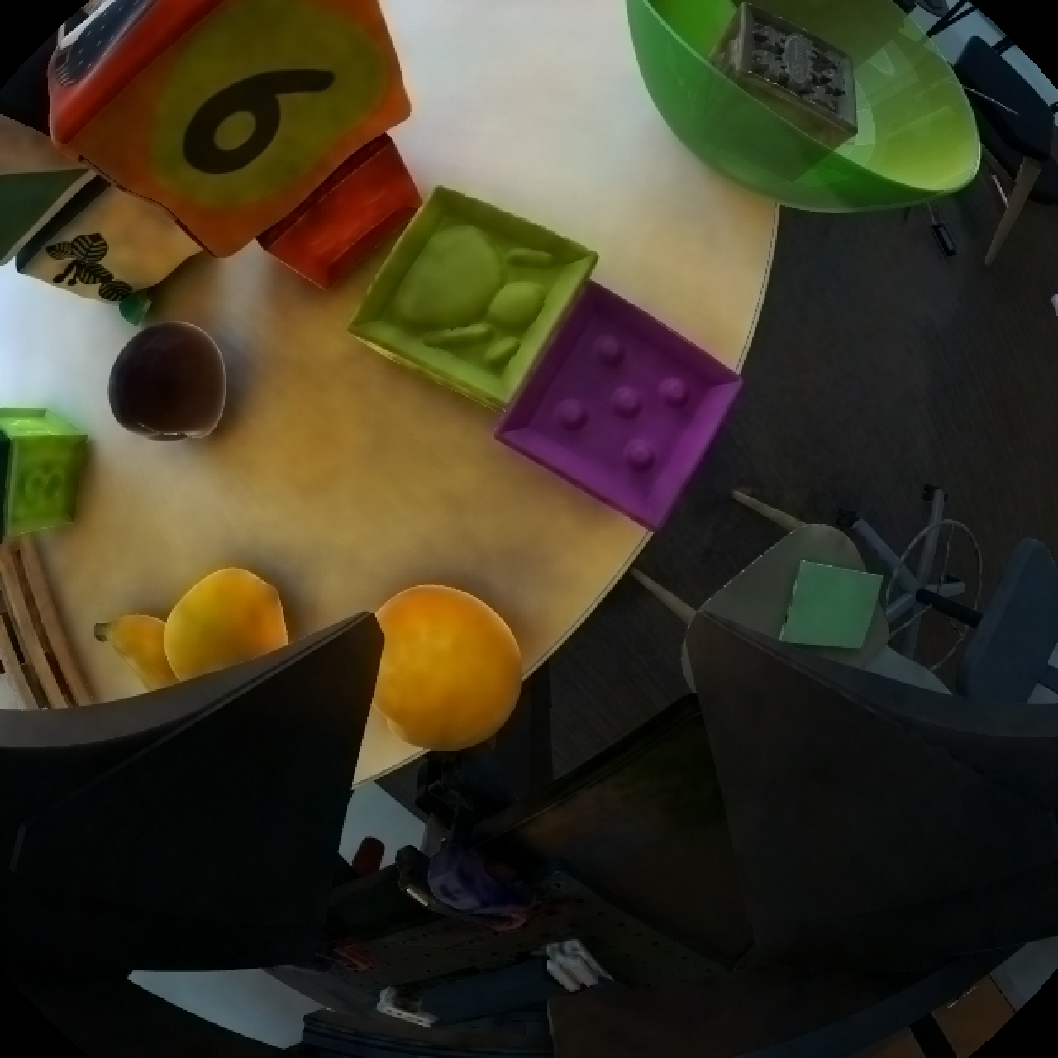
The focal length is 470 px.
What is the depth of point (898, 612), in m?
1.15
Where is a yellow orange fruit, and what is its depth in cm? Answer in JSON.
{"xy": [447, 645], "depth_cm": 14.5}
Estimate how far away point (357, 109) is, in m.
0.08
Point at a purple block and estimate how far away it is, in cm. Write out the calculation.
Location: (622, 377)
Edge pixels: (538, 356), (704, 454)
Span in the image = √((704 - 538)² + (454 - 356)²) = 193 px
Physical span ≈ 5.5 cm
Distance from the camera = focal length · physical span / span in the image = 470 · 5.5 / 193 = 13.4 cm
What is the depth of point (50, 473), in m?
0.16
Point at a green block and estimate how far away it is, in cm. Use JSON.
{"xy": [35, 486], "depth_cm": 15.2}
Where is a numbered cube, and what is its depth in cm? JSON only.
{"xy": [252, 70], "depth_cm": 5.5}
